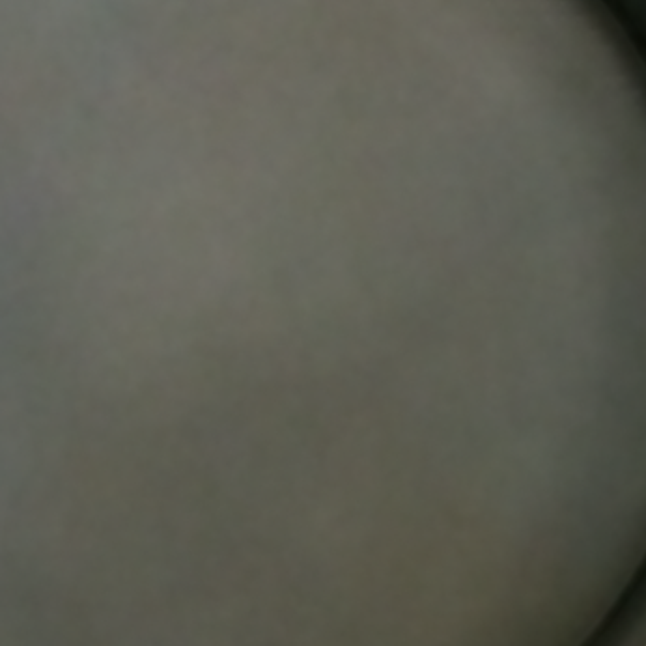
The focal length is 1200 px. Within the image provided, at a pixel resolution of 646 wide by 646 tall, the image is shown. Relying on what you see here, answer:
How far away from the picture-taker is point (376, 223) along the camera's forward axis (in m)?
0.071

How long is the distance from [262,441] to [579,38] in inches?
1.16

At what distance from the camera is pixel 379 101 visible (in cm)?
7.2

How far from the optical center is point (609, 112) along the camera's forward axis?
0.073 m

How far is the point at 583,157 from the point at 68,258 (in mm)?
30

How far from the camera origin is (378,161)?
71mm

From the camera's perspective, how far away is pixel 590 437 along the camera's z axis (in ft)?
0.232

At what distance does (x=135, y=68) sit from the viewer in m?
0.070

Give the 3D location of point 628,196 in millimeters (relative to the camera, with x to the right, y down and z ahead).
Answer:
(17, -7, 72)

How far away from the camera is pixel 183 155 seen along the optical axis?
0.230 ft

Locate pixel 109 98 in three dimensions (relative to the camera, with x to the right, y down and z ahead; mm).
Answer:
(-12, -13, 70)

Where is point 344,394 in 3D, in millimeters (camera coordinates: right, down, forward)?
(1, 4, 70)

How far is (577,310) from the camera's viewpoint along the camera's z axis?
0.234 ft

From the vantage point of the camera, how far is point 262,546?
0.225ft

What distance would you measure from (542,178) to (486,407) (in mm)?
14
